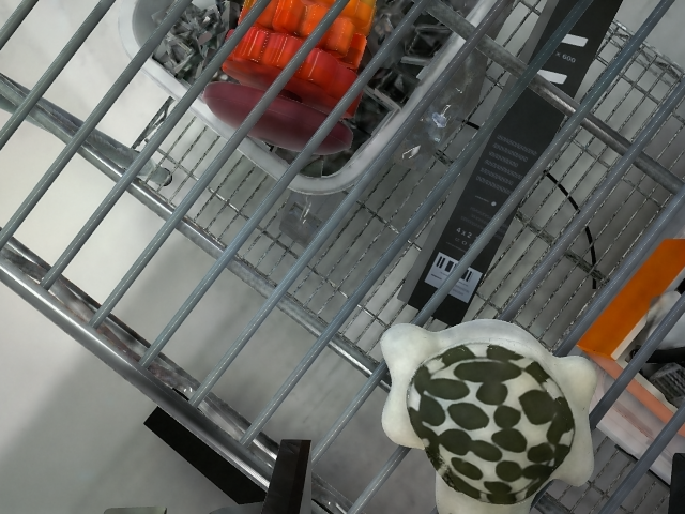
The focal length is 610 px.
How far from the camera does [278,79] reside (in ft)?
0.620

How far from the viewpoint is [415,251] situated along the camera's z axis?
2.958 feet

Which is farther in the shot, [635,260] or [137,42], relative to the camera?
[137,42]

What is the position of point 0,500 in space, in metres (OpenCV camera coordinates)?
(-0.510, 0.363, 0.889)

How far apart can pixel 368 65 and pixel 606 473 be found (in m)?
0.882

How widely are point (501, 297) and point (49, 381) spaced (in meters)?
0.684

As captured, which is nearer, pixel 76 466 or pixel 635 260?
pixel 635 260

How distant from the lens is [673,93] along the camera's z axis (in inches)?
7.45

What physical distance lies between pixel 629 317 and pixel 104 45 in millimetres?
807

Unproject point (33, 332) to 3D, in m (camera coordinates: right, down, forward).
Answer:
(-0.464, 0.113, 0.896)

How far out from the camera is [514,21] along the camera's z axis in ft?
2.990

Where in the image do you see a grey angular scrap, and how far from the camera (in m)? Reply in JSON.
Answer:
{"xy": [209, 34], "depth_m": 0.633}

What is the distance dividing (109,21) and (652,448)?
945 mm

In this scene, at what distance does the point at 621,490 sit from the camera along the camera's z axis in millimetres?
187

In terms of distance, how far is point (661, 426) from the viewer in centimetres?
60.0

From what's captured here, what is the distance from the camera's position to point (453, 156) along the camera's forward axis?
906 mm

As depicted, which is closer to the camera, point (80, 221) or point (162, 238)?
point (162, 238)

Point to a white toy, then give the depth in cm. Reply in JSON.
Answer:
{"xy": [519, 432], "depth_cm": 16.0}

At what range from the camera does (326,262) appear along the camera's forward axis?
900 millimetres
